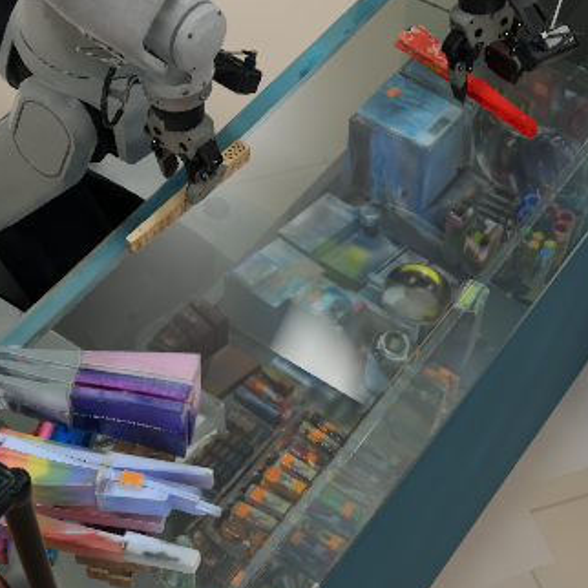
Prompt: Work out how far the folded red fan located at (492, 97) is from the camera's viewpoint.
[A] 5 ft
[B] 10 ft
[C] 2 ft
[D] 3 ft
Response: [A] 5 ft

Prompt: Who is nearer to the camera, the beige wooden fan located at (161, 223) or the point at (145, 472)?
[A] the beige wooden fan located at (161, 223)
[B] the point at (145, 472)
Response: [B] the point at (145, 472)

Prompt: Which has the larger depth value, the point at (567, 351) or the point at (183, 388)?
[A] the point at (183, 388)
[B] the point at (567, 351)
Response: [B] the point at (567, 351)

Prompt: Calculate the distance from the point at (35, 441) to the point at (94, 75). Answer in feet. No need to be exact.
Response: 2 ft

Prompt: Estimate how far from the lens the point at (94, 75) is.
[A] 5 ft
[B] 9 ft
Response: [A] 5 ft

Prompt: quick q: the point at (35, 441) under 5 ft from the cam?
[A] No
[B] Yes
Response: [B] Yes

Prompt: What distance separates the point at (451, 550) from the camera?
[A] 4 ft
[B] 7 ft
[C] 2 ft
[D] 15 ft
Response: [B] 7 ft

